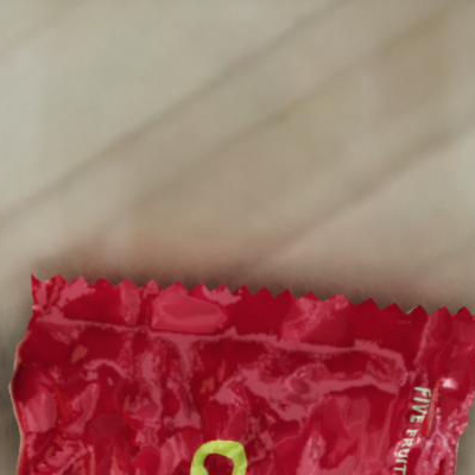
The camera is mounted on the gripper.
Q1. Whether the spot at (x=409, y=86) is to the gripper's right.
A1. Yes.

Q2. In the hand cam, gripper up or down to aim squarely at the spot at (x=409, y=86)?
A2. Up.

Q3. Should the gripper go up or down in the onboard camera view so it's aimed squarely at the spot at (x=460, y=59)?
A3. Up.

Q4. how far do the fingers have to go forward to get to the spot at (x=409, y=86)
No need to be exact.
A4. About 2 cm.

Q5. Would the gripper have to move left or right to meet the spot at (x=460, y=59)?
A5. Right.

